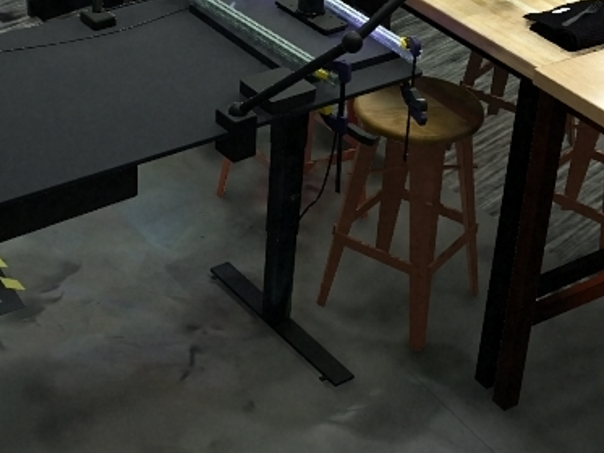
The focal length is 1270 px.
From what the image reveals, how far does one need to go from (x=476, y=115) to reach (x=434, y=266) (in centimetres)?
41.2

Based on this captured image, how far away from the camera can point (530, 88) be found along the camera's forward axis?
2.807 metres

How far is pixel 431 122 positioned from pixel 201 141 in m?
0.825

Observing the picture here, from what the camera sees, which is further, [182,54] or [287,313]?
[287,313]

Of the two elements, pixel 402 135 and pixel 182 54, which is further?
pixel 402 135

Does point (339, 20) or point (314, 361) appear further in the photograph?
point (314, 361)

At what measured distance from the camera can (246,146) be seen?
259.6 cm

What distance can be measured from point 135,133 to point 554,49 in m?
0.968

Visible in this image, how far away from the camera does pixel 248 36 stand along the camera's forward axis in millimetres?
2886

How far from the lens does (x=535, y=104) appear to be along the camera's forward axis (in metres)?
2.824

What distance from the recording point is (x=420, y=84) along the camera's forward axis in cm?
333.0

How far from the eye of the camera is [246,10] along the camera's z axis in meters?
3.001

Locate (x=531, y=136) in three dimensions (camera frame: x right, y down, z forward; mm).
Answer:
(524, -204, 2876)

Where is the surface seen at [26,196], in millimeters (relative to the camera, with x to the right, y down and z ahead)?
(-504, -55, 2344)

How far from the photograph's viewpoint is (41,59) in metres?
2.775

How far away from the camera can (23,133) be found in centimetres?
251.5

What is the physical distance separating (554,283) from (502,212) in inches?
13.09
